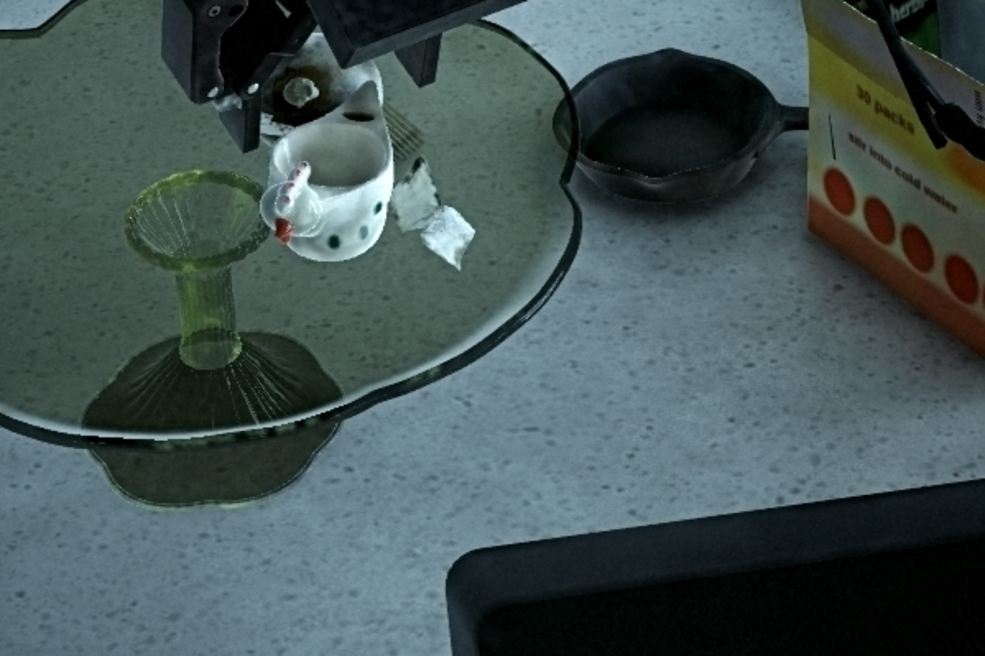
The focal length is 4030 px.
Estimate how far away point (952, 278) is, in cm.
164.9
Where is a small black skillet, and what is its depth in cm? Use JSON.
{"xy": [691, 135], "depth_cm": 178.3}
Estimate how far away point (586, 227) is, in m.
1.74
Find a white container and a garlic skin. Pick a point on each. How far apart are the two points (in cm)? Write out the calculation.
White container: at (347, 160), depth: about 156.6 cm
Garlic skin: at (421, 204), depth: about 157.0 cm
Offset in the image plane: about 3.4 cm
Depth offset = 157.0 - 156.6 = 0.4 cm
Distance = sqrt(offset in the image plane^2 + depth offset^2) = sqrt(3.4^2 + 0.4^2) = 3.4 cm
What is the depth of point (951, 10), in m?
1.70
